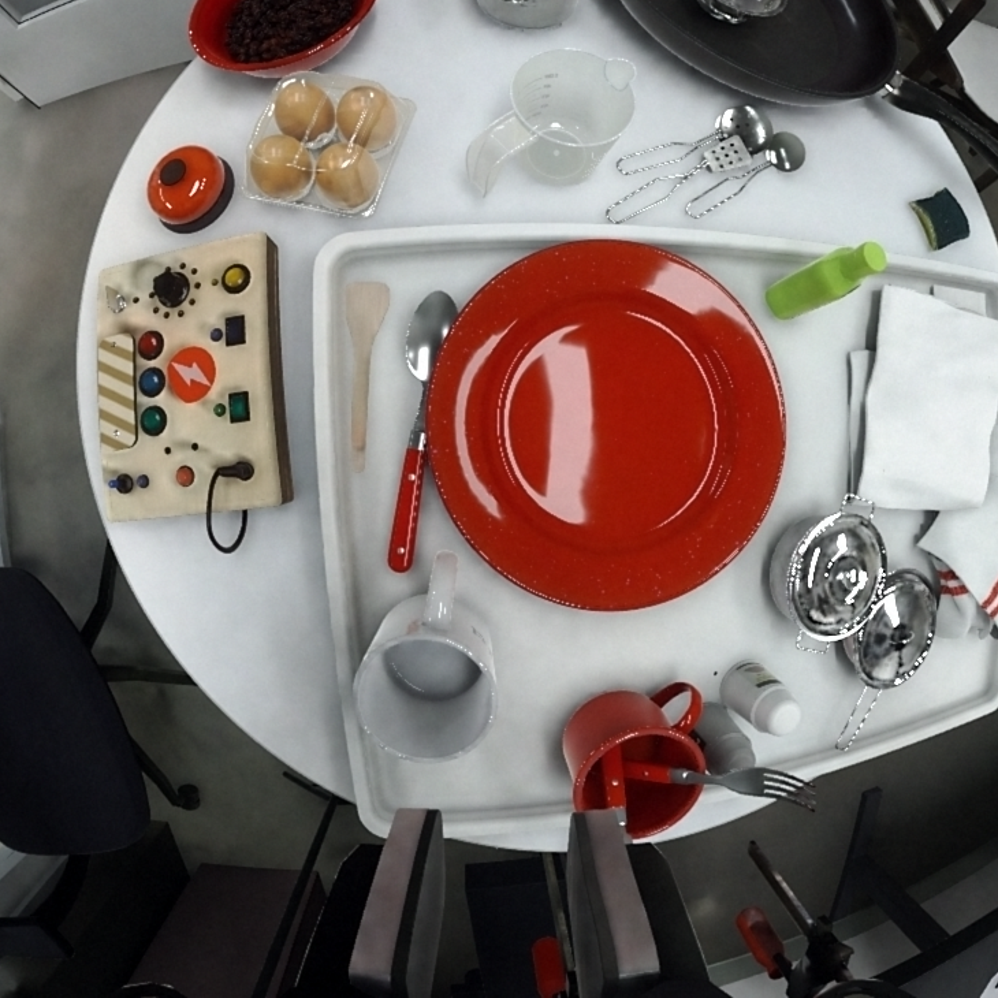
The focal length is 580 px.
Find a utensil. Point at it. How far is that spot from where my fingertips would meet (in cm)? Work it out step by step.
Where the fingertips would meet: pixel (507, 849), depth ≈ 8.2 cm
Utensil: pixel (440, 308), depth ≈ 37.2 cm
Forward = object depth − fingertip depth = 37.2 − 8.2 = 29.0 cm
Right of the fingertips ≈ -4.3 cm
Down from the fingertips ≈ -17.2 cm
Straight-line distance = √(forward² + right² + down²) = √(29.0² + (-4.3)² + (-17.2)²) = 34.0 cm
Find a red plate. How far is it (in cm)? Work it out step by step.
Location: (551, 457)
Edges: (605, 239), (605, 612)
Size in pixels = 612 − 239 = 373 px
True size ≈ 25.7 cm
Depth = focal length × true size / size in pixels = 580 × 25.7 / 373 = 40.0 cm
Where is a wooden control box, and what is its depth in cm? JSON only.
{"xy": [209, 357], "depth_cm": 35.8}
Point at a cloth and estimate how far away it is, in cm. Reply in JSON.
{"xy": [965, 546], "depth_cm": 38.8}
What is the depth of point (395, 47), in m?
0.385
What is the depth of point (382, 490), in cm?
39.3
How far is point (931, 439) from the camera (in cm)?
39.0
